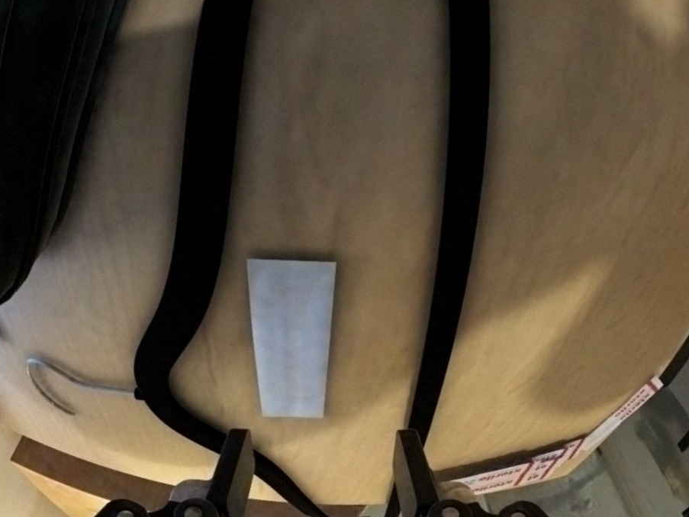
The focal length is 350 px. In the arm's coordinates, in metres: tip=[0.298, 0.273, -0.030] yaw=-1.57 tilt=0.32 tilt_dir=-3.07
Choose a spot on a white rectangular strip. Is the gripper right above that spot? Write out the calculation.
White rectangular strip: pixel (284, 341)
Spot straight below the gripper: (320, 382)
Error right in the picture ~ -0.014 m
Error up in the picture ~ 0.026 m
Picture right, in the arm's axes = (cos(yaw), sin(yaw)) = (cos(-1.57), sin(-1.57)) = (0.001, -1.000)
Picture up, in the arm's axes = (-sin(yaw), cos(yaw)) = (1.000, 0.001)
Move = error right * picture right + error up * picture up = -0.014 * (0.001, -1.000) + 0.026 * (1.000, 0.001) = (0.026, 0.014) m
Goal = tip + move = (0.298, 0.273) + (0.026, 0.014) = (0.324, 0.287) m
Length of the move = sqrt(0.026**2 + 0.014**2) = 0.030 m
Lined up (within 0.02 m)? 0.030 >= 0.02, so no
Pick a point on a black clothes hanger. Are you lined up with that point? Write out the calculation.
Black clothes hanger: pixel (169, 322)
Spot straight below the gripper: (320, 382)
Error right in the picture ~ -0.058 m
Error up in the picture ~ 0.037 m
Picture right, in the arm's axes = (cos(yaw), sin(yaw)) = (cos(-1.57), sin(-1.57)) = (0.001, -1.000)
Picture up, in the arm's axes = (-sin(yaw), cos(yaw)) = (1.000, 0.001)
Move = error right * picture right + error up * picture up = -0.058 * (0.001, -1.000) + 0.037 * (1.000, 0.001) = (0.037, 0.058) m
Goal = tip + move = (0.298, 0.273) + (0.037, 0.058) = (0.335, 0.331) m
Length of the move = sqrt(0.037**2 + 0.058**2) = 0.069 m
Lined up (within 0.02 m)? 0.069 >= 0.02, so no
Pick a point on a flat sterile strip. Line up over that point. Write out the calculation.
Flat sterile strip: pixel (504, 476)
Spot straight below the gripper: (320, 382)
Error right in the picture ~ 0.133 m
Error up in the picture ~ -0.115 m
Picture right, in the arm's axes = (cos(yaw), sin(yaw)) = (cos(-1.57), sin(-1.57)) = (0.001, -1.000)
Picture up, in the arm's axes = (-sin(yaw), cos(yaw)) = (1.000, 0.001)
Move = error right * picture right + error up * picture up = 0.133 * (0.001, -1.000) + (-0.115) * (1.000, 0.001) = (-0.115, -0.133) m
Goal = tip + move = (0.298, 0.273) + (-0.115, -0.133) = (0.183, 0.140) m
Length of the move = sqrt((-0.115)**2 + (-0.133)**2) = 0.176 m
Already lined up (within 0.02 m)? 0.176 >= 0.02, so no
